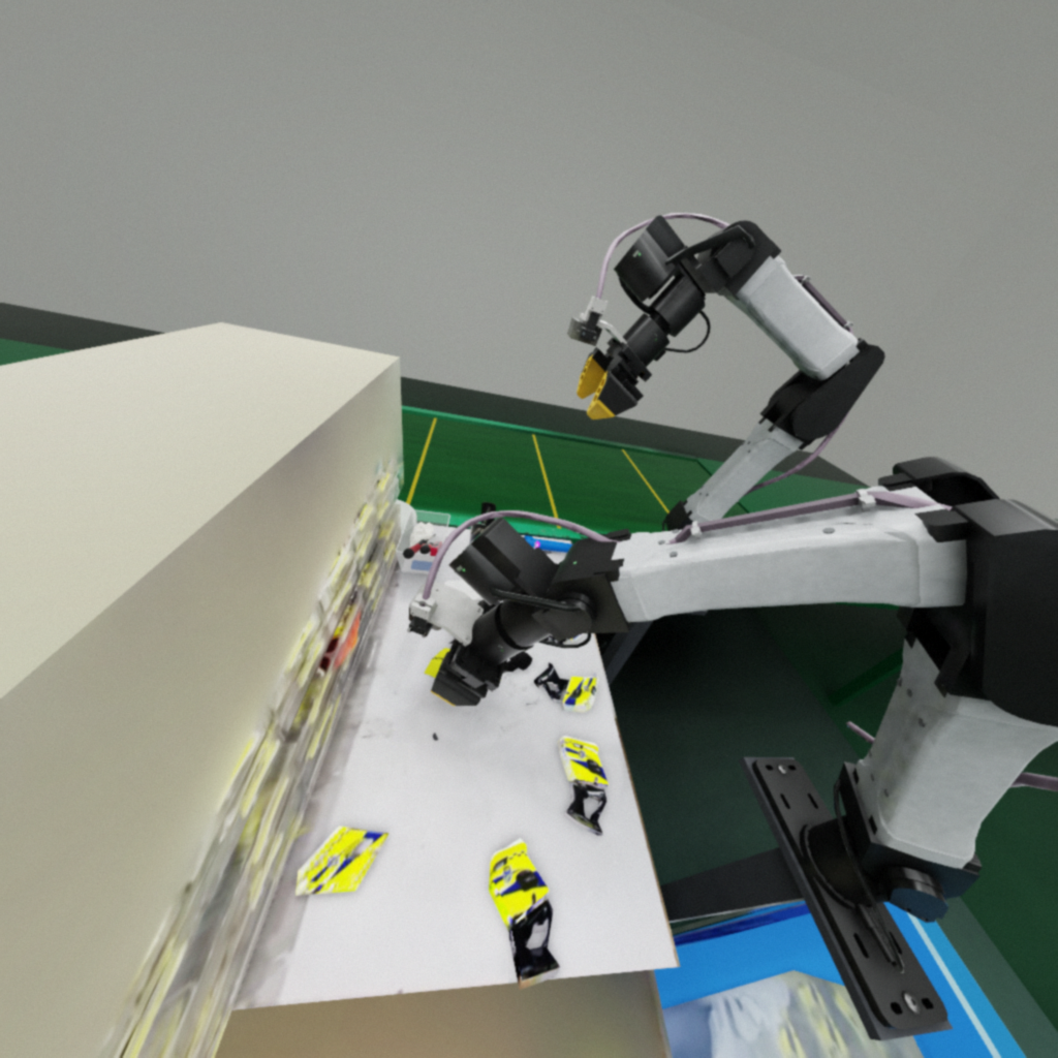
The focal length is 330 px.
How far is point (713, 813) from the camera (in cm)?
106.3
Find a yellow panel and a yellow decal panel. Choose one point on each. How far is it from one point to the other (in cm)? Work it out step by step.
Yellow panel: pixel (515, 890), depth ≈ 31.2 cm
Yellow decal panel: pixel (571, 752), depth ≈ 41.4 cm
Difference in the image plane ≈ 9.0 cm
Depth difference = 41.4 − 31.2 = 10.2 cm
Straight-line distance = √(difference in the image plane² + depth difference²) = √(9.0² + 10.2²) = 13.6 cm
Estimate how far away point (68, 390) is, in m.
0.251
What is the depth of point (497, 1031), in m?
0.336
